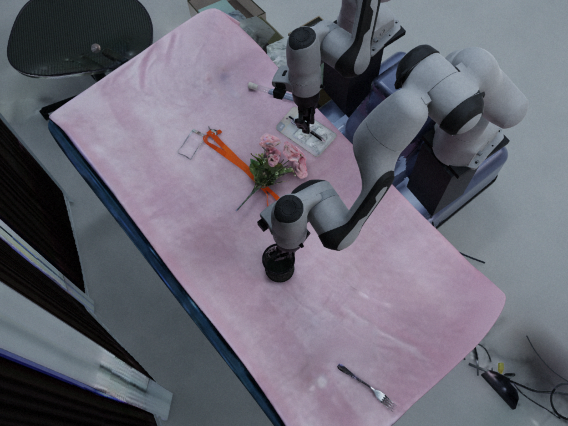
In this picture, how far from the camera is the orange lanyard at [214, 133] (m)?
2.11

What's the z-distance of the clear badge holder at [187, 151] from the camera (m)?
2.10

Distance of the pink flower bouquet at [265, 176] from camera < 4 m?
Yes

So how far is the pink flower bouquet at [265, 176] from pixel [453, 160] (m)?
0.56

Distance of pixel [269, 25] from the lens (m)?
2.81

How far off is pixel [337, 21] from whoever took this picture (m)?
2.22

